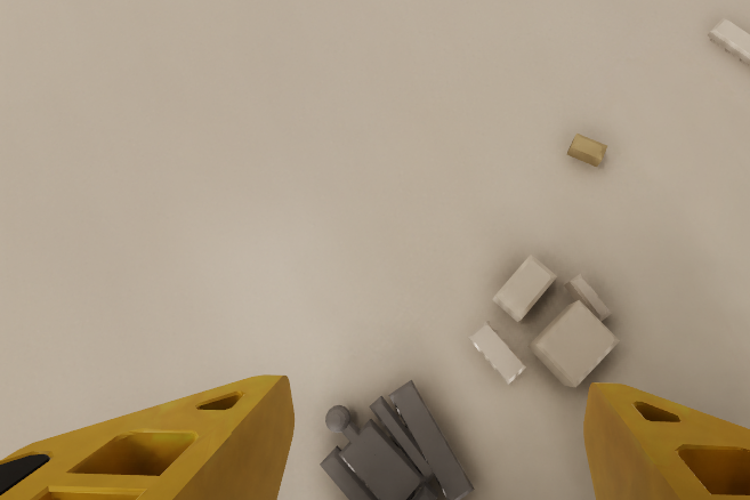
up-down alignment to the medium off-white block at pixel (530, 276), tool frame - down by 1.5 cm
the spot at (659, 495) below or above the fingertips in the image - below
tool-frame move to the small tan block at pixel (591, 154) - right by 4.9 cm, up by 1.2 cm, forward by 9.3 cm
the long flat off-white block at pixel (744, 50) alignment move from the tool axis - right by 10.8 cm, up by 4.1 cm
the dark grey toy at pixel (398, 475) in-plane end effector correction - left by 1.1 cm, down by 5.9 cm
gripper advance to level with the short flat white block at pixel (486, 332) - 5.6 cm
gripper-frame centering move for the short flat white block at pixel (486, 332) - right by 1.4 cm, down by 3.2 cm
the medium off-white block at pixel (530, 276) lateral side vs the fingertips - right
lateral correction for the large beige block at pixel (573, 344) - right
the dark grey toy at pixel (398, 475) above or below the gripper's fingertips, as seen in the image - below
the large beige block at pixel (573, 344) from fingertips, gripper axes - right by 3.7 cm, down by 2.5 cm, forward by 4.4 cm
